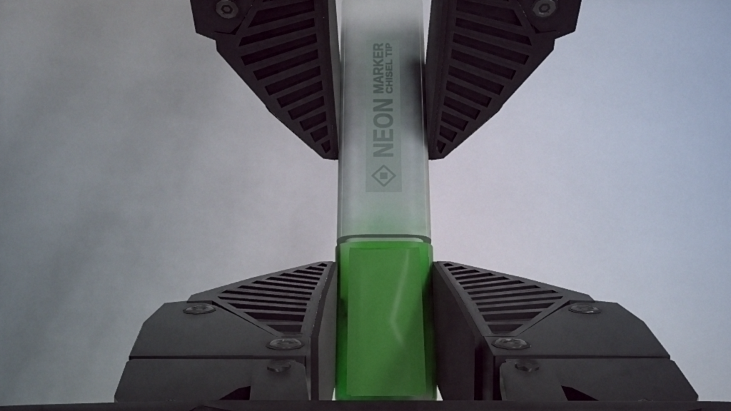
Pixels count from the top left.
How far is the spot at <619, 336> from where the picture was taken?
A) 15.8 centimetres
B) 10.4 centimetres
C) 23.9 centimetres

B)

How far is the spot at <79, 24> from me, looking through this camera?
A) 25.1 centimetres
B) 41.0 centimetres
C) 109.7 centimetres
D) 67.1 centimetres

B)

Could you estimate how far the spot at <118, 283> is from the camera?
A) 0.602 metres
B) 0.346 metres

B)

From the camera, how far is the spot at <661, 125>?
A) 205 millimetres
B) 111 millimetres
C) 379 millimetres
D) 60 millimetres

C)

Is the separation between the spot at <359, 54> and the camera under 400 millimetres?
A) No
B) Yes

B)

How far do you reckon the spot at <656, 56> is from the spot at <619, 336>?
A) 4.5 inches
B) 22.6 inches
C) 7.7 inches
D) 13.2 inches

D)

